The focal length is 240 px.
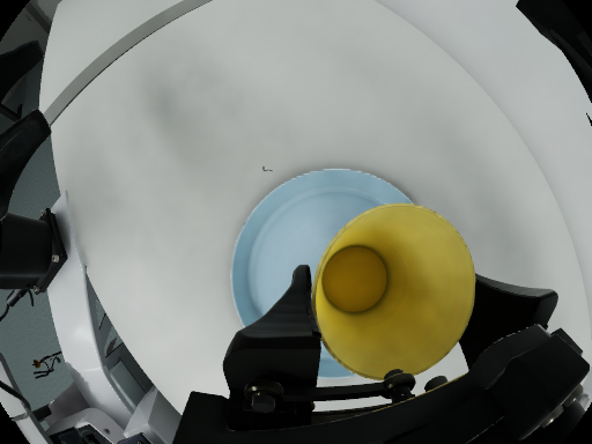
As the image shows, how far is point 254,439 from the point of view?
35mm

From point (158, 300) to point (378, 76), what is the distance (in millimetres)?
355

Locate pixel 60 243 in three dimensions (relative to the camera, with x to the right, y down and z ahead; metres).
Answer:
(-0.294, 0.027, 0.194)

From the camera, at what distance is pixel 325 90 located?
0.791ft

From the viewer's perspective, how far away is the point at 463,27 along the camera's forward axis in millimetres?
204

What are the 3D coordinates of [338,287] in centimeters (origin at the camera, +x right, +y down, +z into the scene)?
(3.0, 4.6, 16.4)

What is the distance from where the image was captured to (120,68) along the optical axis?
9.89 inches

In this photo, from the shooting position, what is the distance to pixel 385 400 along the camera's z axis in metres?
0.19

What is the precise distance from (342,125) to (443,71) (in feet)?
0.69

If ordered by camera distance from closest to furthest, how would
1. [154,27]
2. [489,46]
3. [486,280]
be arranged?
[486,280] < [489,46] < [154,27]

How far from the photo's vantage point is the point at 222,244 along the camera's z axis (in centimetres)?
21.2

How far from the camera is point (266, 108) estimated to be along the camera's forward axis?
9.28 inches

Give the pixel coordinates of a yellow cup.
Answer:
(404, 308)

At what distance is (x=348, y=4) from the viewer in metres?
0.28

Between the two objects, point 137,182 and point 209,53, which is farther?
point 209,53

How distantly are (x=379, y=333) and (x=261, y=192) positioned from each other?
15.7 cm

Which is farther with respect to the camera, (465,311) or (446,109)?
(446,109)

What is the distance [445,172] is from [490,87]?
20.4 centimetres
